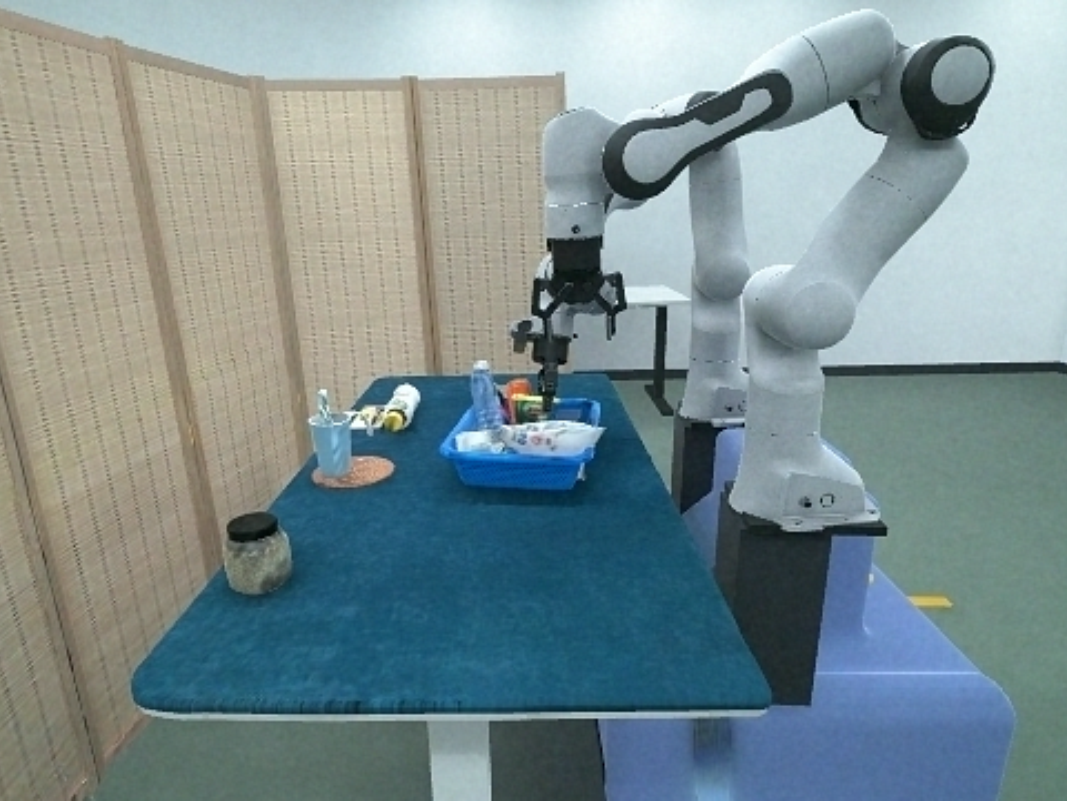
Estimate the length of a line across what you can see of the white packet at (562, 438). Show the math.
Actual span ≈ 18.4 cm
Opposite edges: (495, 438), (600, 438)
Apparent span = 600 - 495 = 105 px
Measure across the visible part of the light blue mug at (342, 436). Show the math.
Actual span ≈ 11.6 cm
Opposite edges: (337, 414), (351, 471)
Apparent span = sqrt((351 - 337)^2 + (471 - 414)^2) = 59 px
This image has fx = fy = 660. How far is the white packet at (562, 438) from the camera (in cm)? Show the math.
Depth = focal length * actual span / apparent span = 660 * 18.4 / 105 = 115.7 cm
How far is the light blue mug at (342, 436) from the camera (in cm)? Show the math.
Depth = focal length * actual span / apparent span = 660 * 11.6 / 59 = 129.8 cm
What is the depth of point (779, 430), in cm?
101.2
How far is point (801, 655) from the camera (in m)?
1.096
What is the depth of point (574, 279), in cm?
101.5
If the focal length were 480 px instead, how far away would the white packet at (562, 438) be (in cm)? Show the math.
Depth = focal length * actual span / apparent span = 480 * 18.4 / 105 = 84.1 cm
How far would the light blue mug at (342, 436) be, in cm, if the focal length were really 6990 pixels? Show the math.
Depth = focal length * actual span / apparent span = 6990 * 11.6 / 59 = 1374.3 cm
